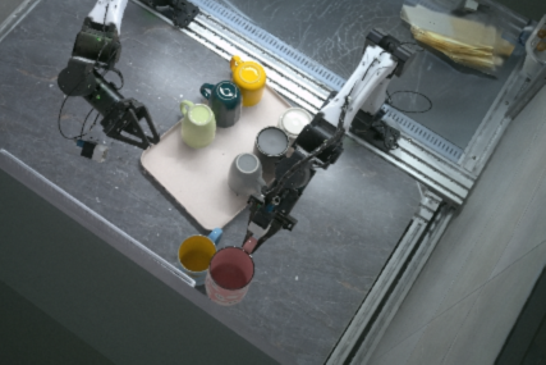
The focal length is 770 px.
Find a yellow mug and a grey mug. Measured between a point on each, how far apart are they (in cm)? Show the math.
Yellow mug: pixel (249, 87), depth ≈ 184.7 cm
Grey mug: pixel (244, 164), depth ≈ 175.5 cm
Offset across the image ≈ 18.4 cm
Depth offset = 184.7 − 175.5 = 9.2 cm
Straight-line distance = √(offset across the image² + depth offset²) = √(18.4² + 9.2²) = 20.6 cm
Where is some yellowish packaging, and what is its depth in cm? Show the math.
Position in the image: (448, 22)
Opposite edges: (401, 8), (513, 49)
Size in pixels = √((513 − 401)² + (49 − 8)²) = 119 px
Actual size ≈ 31.5 cm
Distance from the camera = focal length × actual size ÷ size in pixels = 770 × 31.5 ÷ 119 = 203.8 cm
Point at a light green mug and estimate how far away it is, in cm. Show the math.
Position in the image: (196, 129)
Opposite edges: (181, 125), (215, 122)
Size in pixels = √((215 − 181)² + (125 − 122)²) = 34 px
Actual size ≈ 8.1 cm
Distance from the camera = focal length × actual size ÷ size in pixels = 770 × 8.1 ÷ 34 = 183.4 cm
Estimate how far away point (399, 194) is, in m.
1.860
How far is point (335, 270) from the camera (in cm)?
177.5
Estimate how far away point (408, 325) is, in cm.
151.3
